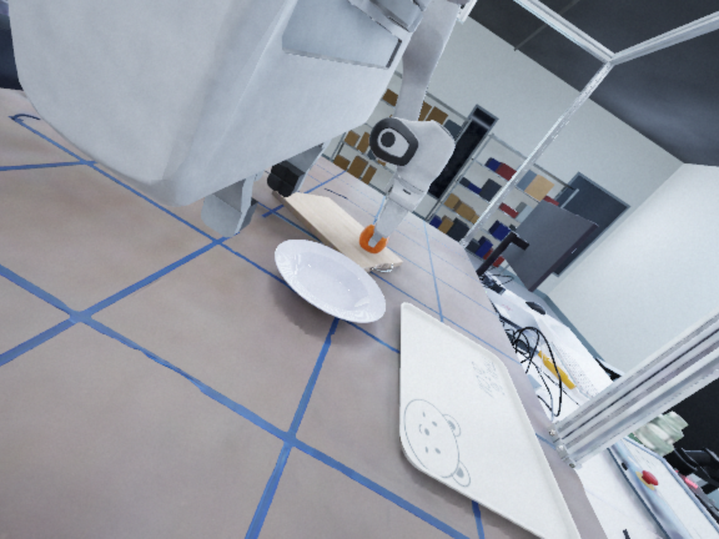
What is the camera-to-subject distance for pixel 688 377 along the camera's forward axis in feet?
1.556

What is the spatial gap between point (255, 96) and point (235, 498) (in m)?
0.301

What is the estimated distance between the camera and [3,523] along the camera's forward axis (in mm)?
180

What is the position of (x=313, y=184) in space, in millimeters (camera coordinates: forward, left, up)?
(1122, 168, 303)

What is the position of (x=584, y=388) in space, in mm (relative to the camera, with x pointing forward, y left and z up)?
(1086, -739, -395)

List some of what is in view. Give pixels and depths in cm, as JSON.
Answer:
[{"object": "white round plate", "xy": [318, 277], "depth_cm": 60.1}, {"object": "white tray", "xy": [461, 444], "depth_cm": 45.0}]

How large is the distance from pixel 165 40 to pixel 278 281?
49.6 cm

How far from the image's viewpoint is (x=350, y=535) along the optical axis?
281mm

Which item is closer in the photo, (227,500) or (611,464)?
(227,500)

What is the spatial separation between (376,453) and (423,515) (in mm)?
73

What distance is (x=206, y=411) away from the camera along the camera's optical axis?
297 millimetres

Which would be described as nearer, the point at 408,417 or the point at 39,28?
the point at 39,28

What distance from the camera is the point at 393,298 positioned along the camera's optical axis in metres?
0.719

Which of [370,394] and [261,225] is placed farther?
[261,225]

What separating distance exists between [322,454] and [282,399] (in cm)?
7.1

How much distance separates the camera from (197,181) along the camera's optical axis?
0.070 m

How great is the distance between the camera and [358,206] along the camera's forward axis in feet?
3.942

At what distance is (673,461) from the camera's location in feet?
3.237
